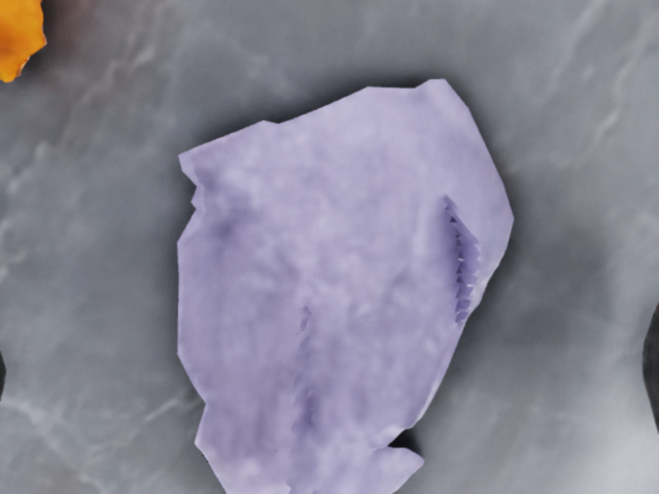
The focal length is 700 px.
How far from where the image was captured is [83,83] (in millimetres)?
112

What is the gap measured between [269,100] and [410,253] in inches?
1.37

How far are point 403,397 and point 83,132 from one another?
2.56 inches

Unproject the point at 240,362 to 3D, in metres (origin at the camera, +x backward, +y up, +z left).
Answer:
(-0.104, -0.017, 0.013)

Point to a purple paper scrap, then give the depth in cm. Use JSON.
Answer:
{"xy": [335, 225], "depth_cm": 9.9}

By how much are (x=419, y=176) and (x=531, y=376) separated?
0.042 metres

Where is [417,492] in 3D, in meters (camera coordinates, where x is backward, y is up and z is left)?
(-0.120, -0.042, -0.015)

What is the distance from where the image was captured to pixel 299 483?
0.099 metres

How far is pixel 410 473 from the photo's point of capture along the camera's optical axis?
0.380 ft

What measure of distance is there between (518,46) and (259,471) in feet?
0.247

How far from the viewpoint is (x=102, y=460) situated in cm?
12.0

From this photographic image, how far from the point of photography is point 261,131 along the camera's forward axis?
0.101 meters

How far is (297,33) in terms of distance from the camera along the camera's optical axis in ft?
0.363

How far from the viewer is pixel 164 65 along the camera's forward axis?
0.111m

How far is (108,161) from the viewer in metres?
0.113
